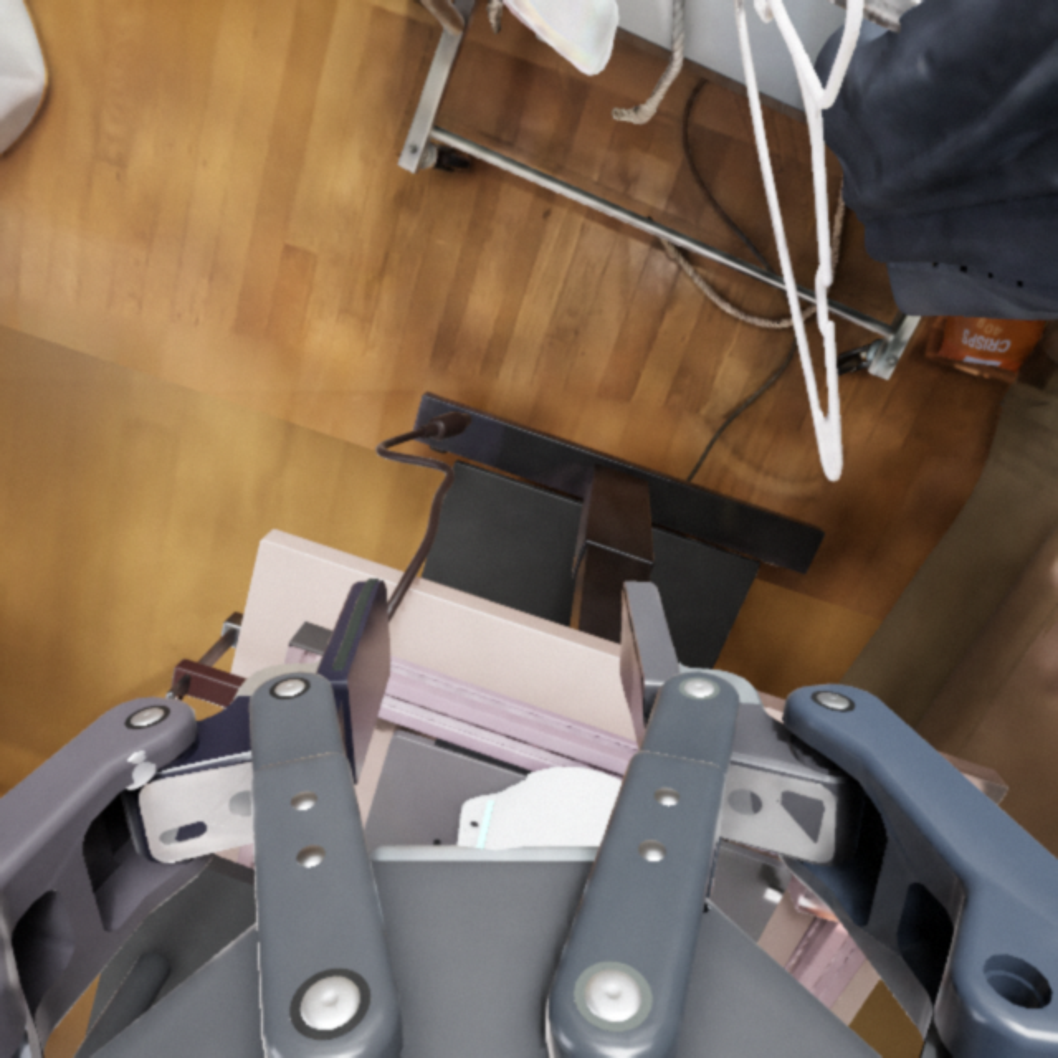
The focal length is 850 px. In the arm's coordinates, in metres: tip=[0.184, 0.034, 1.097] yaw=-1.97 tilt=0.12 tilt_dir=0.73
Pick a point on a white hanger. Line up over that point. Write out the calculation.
White hanger: pixel (814, 93)
Going straight down, the gripper lands at: (608, 272)
Error right in the image ≈ 0.122 m
Error up in the image ≈ 0.141 m
Image right, in the arm's axes = (cos(yaw), sin(yaw)) = (cos(-1.97), sin(-1.97)) = (-0.389, -0.921)
Image up, in the arm's axes = (-sin(yaw), cos(yaw)) = (0.921, -0.389)
Move = error right * image right + error up * image up = 0.122 * (-0.389, -0.921) + 0.141 * (0.921, -0.389) = (0.082, -0.167) m
Target = tip + move = (0.184, 0.034) + (0.082, -0.167) = (0.266, -0.133) m
Distance to move = sqrt(0.082^2 + (-0.167)^2) = 0.186 m
Lined up before the move (within 0.02 m)? 0.186 >= 0.02, so no
